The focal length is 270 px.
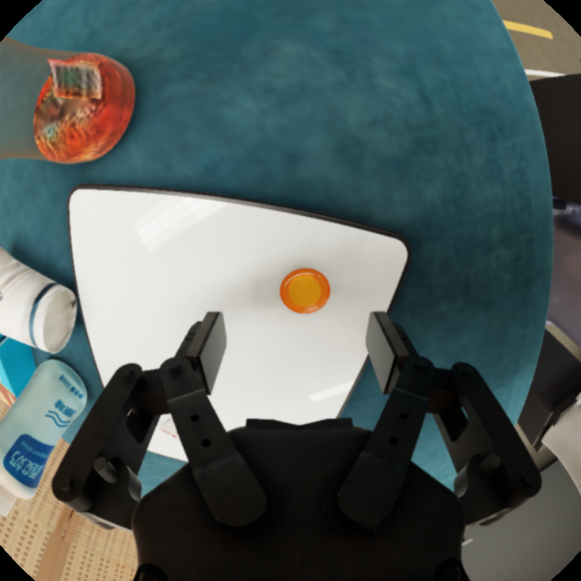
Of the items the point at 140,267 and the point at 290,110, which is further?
the point at 140,267

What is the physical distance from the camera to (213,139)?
0.12 m

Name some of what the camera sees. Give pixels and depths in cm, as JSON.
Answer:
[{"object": "orange disc", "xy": [311, 290], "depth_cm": 14.7}, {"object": "white paper cup", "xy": [45, 313], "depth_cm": 12.5}]

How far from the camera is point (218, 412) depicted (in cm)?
21.1

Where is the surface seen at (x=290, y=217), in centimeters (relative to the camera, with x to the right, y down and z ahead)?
(0.0, -3.9, 13.9)

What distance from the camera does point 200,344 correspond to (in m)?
0.10

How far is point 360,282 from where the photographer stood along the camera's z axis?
0.511ft

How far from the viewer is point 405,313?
17.2cm

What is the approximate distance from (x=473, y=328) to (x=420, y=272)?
0.08 meters

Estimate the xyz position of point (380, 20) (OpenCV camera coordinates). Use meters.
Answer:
(0.050, -0.154, 0.088)

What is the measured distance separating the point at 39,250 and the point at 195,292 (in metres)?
0.15

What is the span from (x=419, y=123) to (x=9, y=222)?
1.058 feet

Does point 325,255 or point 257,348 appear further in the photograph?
point 257,348

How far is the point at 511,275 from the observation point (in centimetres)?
15.7

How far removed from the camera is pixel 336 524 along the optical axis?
0.04 meters

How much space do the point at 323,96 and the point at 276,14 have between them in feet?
0.20

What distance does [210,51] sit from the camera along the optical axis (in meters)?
0.10
